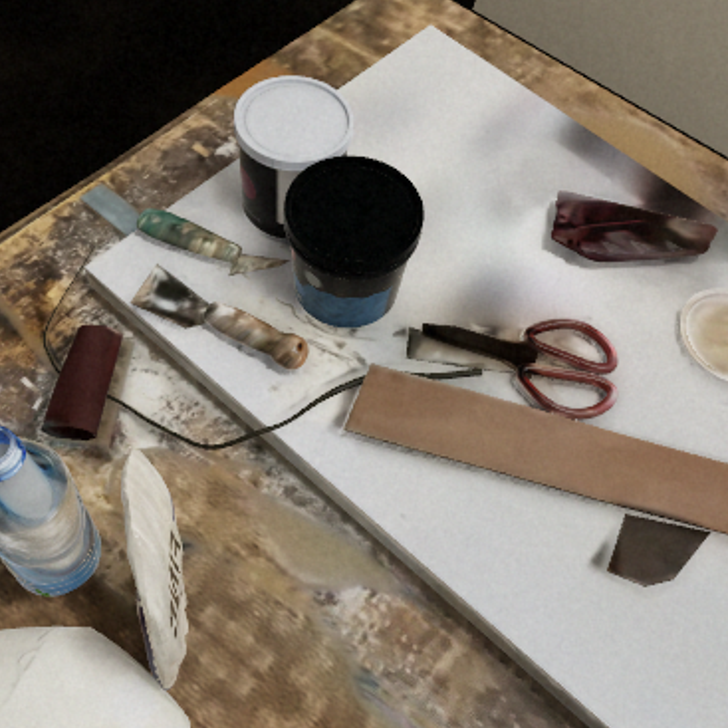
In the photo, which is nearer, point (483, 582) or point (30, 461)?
point (30, 461)

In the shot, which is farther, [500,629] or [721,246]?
[721,246]

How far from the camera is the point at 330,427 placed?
2.733 ft

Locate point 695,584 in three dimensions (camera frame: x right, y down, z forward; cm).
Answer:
(28.7, 19.0, 78.6)

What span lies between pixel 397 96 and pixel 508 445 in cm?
45.4

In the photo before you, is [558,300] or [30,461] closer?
[30,461]

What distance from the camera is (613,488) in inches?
32.04

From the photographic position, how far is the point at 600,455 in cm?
82.9

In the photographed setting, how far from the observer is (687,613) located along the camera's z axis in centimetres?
77.3

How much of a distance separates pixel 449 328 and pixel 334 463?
0.578 ft

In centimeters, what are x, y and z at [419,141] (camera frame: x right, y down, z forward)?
(6.3, -25.2, 101.2)

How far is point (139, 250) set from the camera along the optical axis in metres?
0.911

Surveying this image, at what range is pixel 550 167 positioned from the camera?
3.313ft

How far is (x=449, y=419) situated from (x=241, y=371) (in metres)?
0.197

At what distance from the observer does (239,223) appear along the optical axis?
0.937 metres

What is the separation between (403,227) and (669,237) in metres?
0.319

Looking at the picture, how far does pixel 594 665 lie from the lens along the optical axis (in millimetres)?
748
